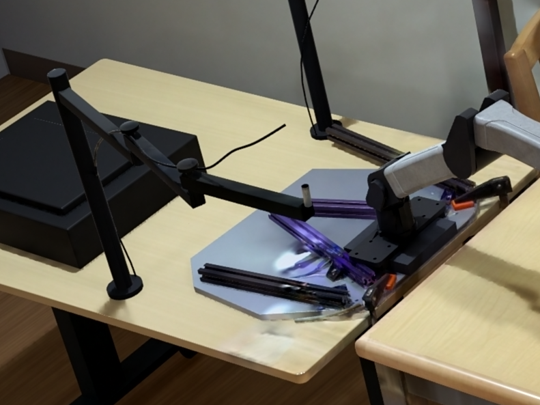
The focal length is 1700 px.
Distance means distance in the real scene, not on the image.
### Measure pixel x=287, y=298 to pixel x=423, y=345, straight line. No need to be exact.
1 foot

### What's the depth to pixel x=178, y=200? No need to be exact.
11 feet

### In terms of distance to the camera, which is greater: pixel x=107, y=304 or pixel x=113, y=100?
pixel x=113, y=100

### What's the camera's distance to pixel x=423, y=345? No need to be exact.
9 feet

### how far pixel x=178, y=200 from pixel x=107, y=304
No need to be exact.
1 foot

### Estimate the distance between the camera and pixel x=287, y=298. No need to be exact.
9 feet

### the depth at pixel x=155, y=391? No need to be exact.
13 feet

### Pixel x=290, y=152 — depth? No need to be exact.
11 feet

